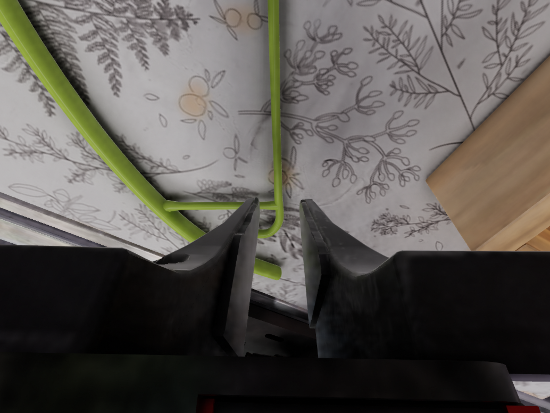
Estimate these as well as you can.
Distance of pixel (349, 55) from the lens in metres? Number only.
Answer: 0.136
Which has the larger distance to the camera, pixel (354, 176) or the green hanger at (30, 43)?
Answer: pixel (354, 176)
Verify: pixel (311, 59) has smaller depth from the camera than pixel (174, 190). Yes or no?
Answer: yes
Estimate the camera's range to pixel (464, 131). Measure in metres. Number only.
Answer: 0.157
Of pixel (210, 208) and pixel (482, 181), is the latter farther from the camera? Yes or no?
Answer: no
